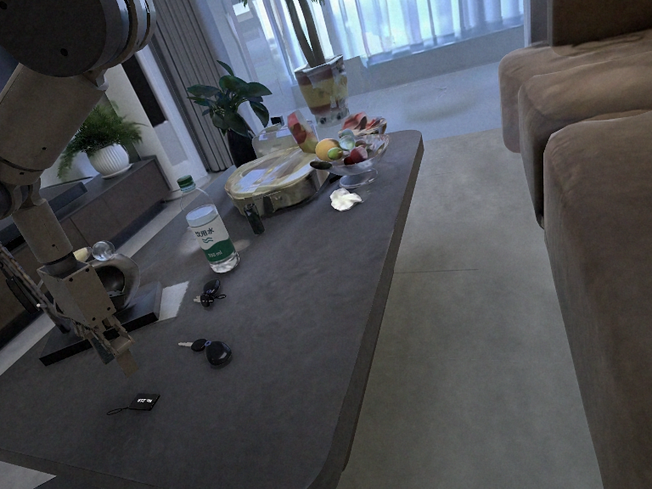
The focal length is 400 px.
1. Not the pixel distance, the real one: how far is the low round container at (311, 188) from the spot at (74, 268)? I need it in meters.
It comes to 0.662 metres.
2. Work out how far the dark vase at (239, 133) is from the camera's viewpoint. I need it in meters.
Depth: 1.362 metres.
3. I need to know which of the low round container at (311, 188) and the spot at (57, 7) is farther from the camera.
The low round container at (311, 188) is the more distant one.
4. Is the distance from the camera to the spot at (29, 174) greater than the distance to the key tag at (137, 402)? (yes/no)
no
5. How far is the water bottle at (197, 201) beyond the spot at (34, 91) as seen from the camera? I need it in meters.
Looks like 0.454 metres.
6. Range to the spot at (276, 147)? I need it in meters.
It's about 1.341 metres away.
